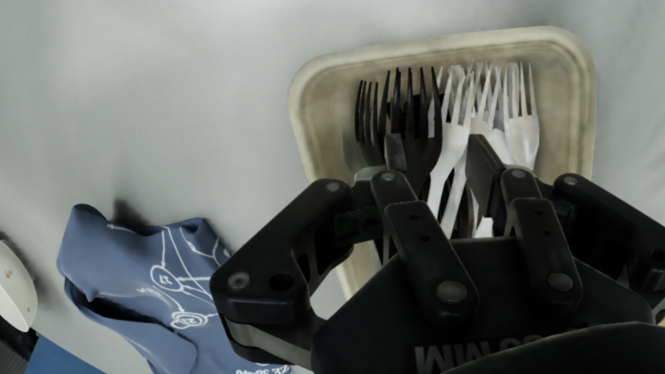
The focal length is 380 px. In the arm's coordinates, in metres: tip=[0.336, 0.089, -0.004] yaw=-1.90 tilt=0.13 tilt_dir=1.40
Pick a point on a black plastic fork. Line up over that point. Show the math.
Black plastic fork: at (424, 151)
Going straight down, the gripper lands at: (430, 119)
Gap right in the picture ≈ -0.003 m
Gap up in the picture ≈ -0.014 m
Picture right, in the arm's axes = (cos(yaw), sin(yaw)) = (cos(-1.90), sin(-1.90)) = (-0.323, -0.946)
Picture up, in the arm's axes = (-sin(yaw), cos(yaw)) = (0.946, -0.323)
Move = gap right * picture right + gap up * picture up = -0.003 * (-0.323, -0.946) + (-0.014) * (0.946, -0.323) = (-0.012, 0.007) m
Target = tip + move = (0.336, 0.089) + (-0.012, 0.007) = (0.324, 0.096) m
Length of the move = sqrt((-0.012)^2 + 0.007^2) = 0.014 m
Lined up already (within 0.02 m)? 0.014 < 0.02, so yes
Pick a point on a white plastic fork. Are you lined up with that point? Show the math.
White plastic fork: at (456, 146)
Going straight down, the gripper lands at: (430, 119)
Gap right in the picture ≈ 0.015 m
Gap up in the picture ≈ -0.014 m
Picture right, in the arm's axes = (cos(yaw), sin(yaw)) = (cos(-1.90), sin(-1.90)) = (-0.323, -0.946)
Picture up, in the arm's axes = (-sin(yaw), cos(yaw)) = (0.946, -0.323)
Move = gap right * picture right + gap up * picture up = 0.015 * (-0.323, -0.946) + (-0.014) * (0.946, -0.323) = (-0.018, -0.010) m
Target = tip + move = (0.336, 0.089) + (-0.018, -0.010) = (0.318, 0.079) m
Length of the move = sqrt((-0.018)^2 + (-0.010)^2) = 0.021 m
Lined up (within 0.02 m)? 0.021 >= 0.02, so no
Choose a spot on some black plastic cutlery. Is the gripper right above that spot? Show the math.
Black plastic cutlery: at (367, 151)
Going straight down, the gripper lands at: (430, 119)
Gap right in the picture ≈ -0.035 m
Gap up in the picture ≈ -0.021 m
Picture right, in the arm's axes = (cos(yaw), sin(yaw)) = (cos(-1.90), sin(-1.90)) = (-0.323, -0.946)
Picture up, in the arm's axes = (-sin(yaw), cos(yaw)) = (0.946, -0.323)
Move = gap right * picture right + gap up * picture up = -0.035 * (-0.323, -0.946) + (-0.021) * (0.946, -0.323) = (-0.009, 0.040) m
Target = tip + move = (0.336, 0.089) + (-0.009, 0.040) = (0.327, 0.129) m
Length of the move = sqrt((-0.009)^2 + 0.040^2) = 0.041 m
Lined up (within 0.02 m)? 0.041 >= 0.02, so no
